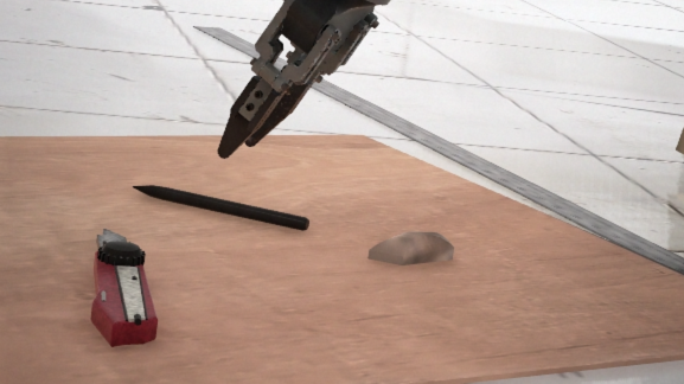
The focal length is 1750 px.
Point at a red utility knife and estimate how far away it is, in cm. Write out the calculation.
Pixel: (126, 294)
Endpoints: (94, 288), (149, 288)
Size in pixels = 149 - 94 = 55 px
Physical size ~ 2.9 cm
Depth = focal length * physical size / size in pixels = 1750 * 2.9 / 55 = 92.3 cm
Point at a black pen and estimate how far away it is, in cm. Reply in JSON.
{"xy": [247, 209], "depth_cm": 113.8}
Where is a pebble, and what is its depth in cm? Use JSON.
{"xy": [395, 251], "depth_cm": 108.5}
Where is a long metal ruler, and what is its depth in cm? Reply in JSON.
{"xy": [564, 211], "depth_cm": 130.2}
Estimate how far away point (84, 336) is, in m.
0.880
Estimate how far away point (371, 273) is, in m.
1.059
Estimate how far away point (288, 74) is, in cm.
107.2
